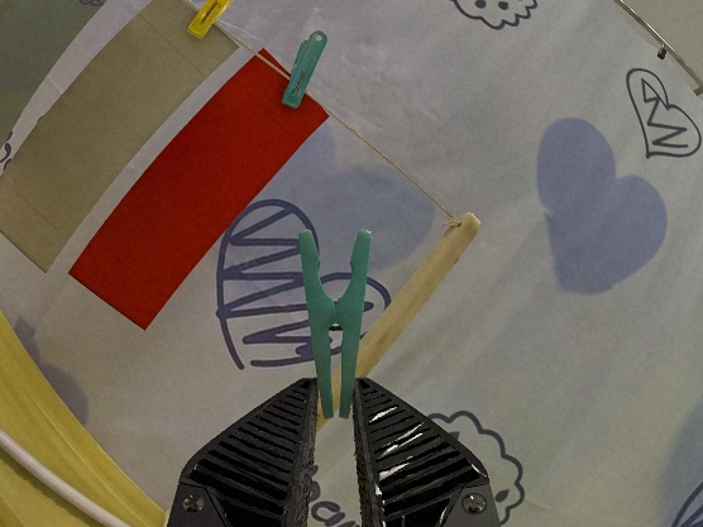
> Which is further into the scene, the red rectangular strip at x=172, y=238 or the teal clothes clip at x=353, y=301? Use a full sentence.
Between the red rectangular strip at x=172, y=238 and the teal clothes clip at x=353, y=301, the greater distance from the camera belongs to the red rectangular strip.
> Guess how far the wooden drying stand at x=390, y=320 is from the lens. Answer in m. Use a full sentence.
Looking through the camera, the wooden drying stand at x=390, y=320 is about 0.324 m away.
> Say how far the wooden drying stand at x=390, y=320 is from point x=387, y=456. Answer in m. Use a full sentence.
Between the wooden drying stand at x=390, y=320 and point x=387, y=456, the distance is 0.240 m.
> What depth does the camera see the yellow clothes clip at x=219, y=1 at, in m? Use a full sentence.
The yellow clothes clip at x=219, y=1 is at a depth of 0.215 m.
> Verify: point x=144, y=178 has smaller depth from the camera than point x=317, y=335.
No.
> Which is closer to where the photo was taken from, point x=438, y=277 or point x=233, y=188? Use a full sentence.
Between point x=438, y=277 and point x=233, y=188, the one more in the foreground is point x=233, y=188.
> How far away does point x=161, y=5 sit from the point where this was shot, in m? Use a full sentence.
Seen from the camera, point x=161, y=5 lies at a depth of 0.205 m.
